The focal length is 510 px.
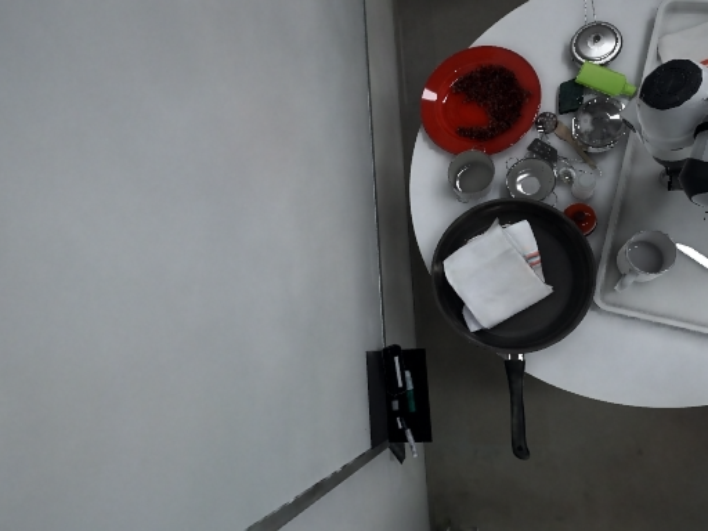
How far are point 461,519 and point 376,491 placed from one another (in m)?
0.726

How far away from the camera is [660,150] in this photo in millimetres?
771

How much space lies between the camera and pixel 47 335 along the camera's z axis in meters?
0.373

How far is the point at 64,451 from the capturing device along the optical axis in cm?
37.6

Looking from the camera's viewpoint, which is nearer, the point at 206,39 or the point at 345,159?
the point at 206,39

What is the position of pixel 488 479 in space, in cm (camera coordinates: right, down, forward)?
(44.6, 70.7, 167.4)

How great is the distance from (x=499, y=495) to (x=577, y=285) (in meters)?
0.969

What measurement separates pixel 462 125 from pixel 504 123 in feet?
0.297

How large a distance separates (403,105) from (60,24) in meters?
1.625

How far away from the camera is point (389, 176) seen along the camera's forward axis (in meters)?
1.582

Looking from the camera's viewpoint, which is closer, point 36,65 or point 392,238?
point 36,65

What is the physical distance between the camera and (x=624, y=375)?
0.962 metres

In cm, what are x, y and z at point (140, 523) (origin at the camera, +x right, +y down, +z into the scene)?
(-18.5, 22.4, 44.0)

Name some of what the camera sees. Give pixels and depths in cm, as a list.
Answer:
- white cloth [504, 291]: 99.4 cm
- small metal container [539, 179]: 105.9 cm
- red plate [440, 122]: 114.4 cm
- white mug [654, 257]: 96.2 cm
- dark green sponge [575, 89]: 105.6 cm

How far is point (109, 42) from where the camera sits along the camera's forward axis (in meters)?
0.466

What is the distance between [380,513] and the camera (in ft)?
3.712

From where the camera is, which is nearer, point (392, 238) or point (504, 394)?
point (392, 238)

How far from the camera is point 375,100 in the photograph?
1510 mm
